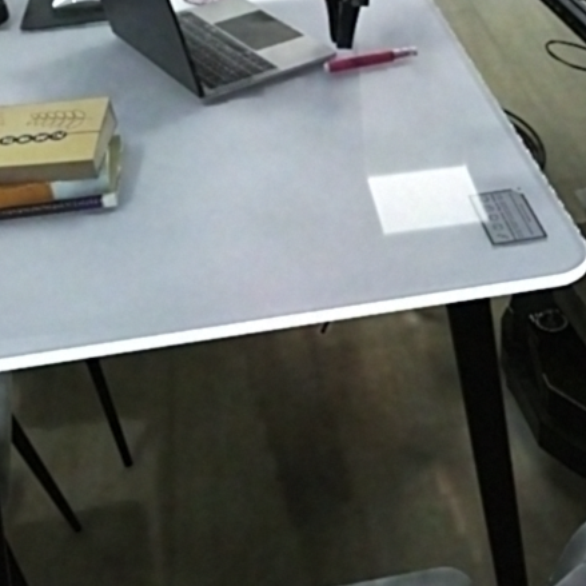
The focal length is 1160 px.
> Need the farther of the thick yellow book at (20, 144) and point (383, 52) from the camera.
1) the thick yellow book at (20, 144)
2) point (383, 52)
2) point (383, 52)
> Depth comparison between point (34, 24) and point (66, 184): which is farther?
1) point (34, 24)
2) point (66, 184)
1) point (34, 24)
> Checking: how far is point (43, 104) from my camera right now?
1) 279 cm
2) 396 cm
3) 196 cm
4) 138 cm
4) 138 cm
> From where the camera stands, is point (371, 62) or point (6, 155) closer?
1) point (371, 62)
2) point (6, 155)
2) point (6, 155)
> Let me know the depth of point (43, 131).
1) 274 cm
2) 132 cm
2) 132 cm
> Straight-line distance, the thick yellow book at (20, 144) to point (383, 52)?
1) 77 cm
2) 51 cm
2) 51 cm
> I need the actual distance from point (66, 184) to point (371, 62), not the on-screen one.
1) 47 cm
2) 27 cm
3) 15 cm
1) 47 cm
